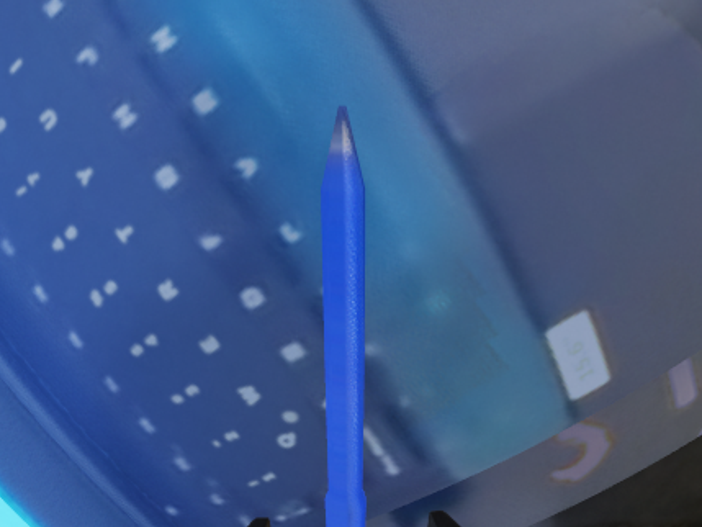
**Question:** Please compare the blue pen at pixel (x=341, y=292) and pixel (x=408, y=495) and say which is nearer to the camera.
**Answer:** the blue pen at pixel (x=341, y=292)

**Question:** Please compare pixel (x=463, y=84) and pixel (x=442, y=450) and say which is nearer to the camera.
**Answer:** pixel (x=463, y=84)

**Question:** Please compare pixel (x=660, y=383) and pixel (x=316, y=259) and say which is nearer to the camera.
**Answer:** pixel (x=316, y=259)

**Question:** Find the distance between the blue pen at pixel (x=341, y=292) and pixel (x=408, y=495).
**Answer:** 74 millimetres

